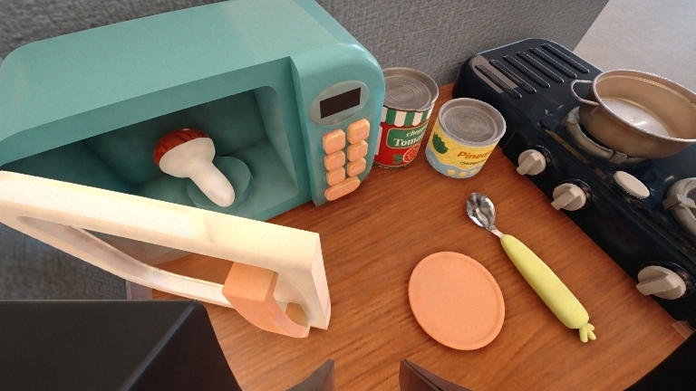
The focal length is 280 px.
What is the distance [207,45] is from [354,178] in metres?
0.16

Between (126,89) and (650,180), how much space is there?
405 millimetres

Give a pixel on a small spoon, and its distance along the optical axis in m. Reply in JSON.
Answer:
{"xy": [578, 319], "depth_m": 0.221}

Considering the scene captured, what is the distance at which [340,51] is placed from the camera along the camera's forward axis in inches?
6.61

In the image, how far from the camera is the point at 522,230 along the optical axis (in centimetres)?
27.9

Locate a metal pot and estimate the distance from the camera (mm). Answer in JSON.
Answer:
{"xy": [655, 125], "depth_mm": 280}

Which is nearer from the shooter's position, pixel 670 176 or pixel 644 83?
pixel 670 176

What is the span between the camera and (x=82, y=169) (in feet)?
0.67

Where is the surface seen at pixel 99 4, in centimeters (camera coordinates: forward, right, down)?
(18.5, -16.4, -12.6)

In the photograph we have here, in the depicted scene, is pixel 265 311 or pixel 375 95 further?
pixel 375 95

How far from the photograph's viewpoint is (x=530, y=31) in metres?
0.41

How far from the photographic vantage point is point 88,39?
0.541ft

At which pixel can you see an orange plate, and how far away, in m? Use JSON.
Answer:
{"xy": [439, 308], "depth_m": 0.232}

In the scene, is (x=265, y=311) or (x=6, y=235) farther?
(x=6, y=235)

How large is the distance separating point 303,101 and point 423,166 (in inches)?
7.33

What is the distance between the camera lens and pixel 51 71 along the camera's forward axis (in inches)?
5.83

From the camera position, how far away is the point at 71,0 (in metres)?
0.18

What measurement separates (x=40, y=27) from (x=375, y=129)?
0.23 meters

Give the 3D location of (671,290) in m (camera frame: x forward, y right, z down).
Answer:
(0.222, 0.255, 0.075)

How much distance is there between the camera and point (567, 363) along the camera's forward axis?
218 mm
